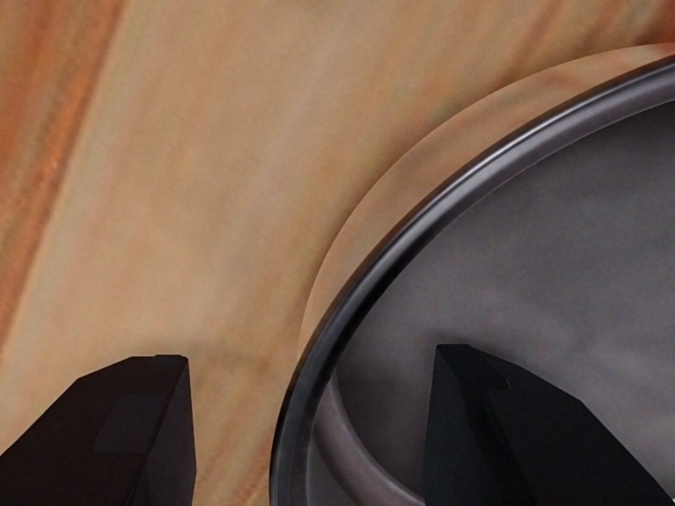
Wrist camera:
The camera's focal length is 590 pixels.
What's the spacing between the jaw tips and point (x=267, y=502)? Say it as you would aloud.
Answer:
four centimetres
how far left or right do the fingers have to go to be in line with point (x=450, y=338)
Say it as you would aloud.
Answer:
right by two centimetres
Looking at this photo, what's the depth of point (x=450, y=338)? Say it as you would aloud.
Answer:
nine centimetres
